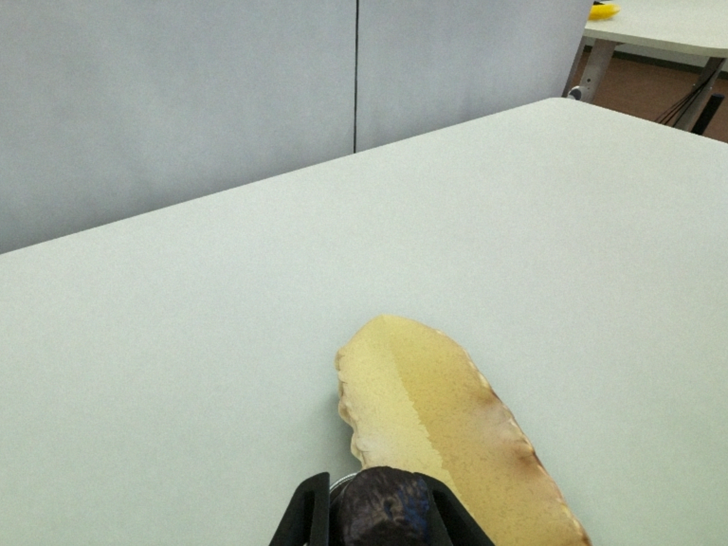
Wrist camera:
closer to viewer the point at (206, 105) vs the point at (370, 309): The point at (370, 309).
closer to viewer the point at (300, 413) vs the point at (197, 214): The point at (300, 413).
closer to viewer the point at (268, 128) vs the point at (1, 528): The point at (1, 528).
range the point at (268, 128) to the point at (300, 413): 27.8 cm.
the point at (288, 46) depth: 34.5 cm.
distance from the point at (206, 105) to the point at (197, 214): 9.3 cm.
